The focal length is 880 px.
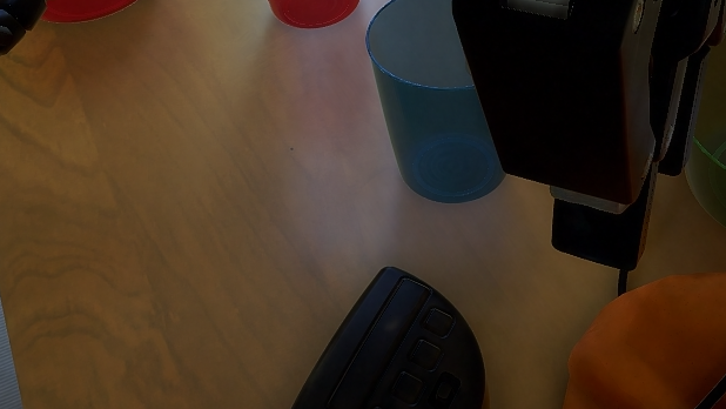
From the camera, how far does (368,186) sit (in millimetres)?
445

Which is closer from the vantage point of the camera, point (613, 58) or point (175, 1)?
point (613, 58)

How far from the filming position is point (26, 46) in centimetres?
55.1

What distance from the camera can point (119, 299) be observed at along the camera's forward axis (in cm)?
41.2

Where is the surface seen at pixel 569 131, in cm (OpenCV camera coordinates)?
(3.5, -1.3, 15.2)

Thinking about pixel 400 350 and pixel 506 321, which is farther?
pixel 506 321

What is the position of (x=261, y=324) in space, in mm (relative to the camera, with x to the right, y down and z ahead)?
(-46, 54, 395)

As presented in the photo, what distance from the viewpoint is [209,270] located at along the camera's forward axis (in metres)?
0.418

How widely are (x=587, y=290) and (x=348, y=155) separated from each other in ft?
0.469

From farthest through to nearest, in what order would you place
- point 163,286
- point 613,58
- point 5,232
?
point 5,232 → point 163,286 → point 613,58

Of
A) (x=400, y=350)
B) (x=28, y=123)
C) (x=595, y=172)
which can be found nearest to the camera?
(x=595, y=172)

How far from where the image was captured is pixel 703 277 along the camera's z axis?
0.328 m

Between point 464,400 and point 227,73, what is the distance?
0.269 metres

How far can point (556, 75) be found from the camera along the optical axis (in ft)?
0.452

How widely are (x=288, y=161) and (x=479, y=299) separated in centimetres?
13.1

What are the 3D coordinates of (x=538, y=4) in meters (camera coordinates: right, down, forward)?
(0.026, -0.029, 0.130)

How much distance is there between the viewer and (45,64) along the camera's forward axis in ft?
1.763

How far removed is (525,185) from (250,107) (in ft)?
0.527

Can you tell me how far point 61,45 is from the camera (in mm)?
548

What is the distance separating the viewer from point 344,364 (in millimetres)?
331

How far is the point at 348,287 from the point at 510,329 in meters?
0.076

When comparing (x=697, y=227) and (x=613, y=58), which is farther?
(x=697, y=227)

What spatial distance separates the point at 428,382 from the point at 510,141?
0.586ft
